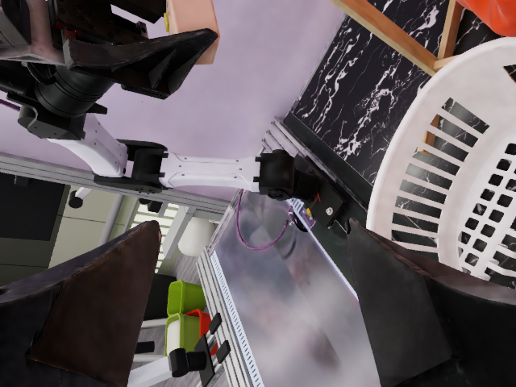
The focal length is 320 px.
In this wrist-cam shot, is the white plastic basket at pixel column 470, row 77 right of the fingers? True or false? true
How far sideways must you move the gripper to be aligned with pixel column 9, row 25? 0.18 m left
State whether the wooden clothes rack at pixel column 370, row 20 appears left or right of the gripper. right
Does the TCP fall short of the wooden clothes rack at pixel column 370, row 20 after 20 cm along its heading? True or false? true
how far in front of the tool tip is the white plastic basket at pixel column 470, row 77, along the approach around 0.25 m
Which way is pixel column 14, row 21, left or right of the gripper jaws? left
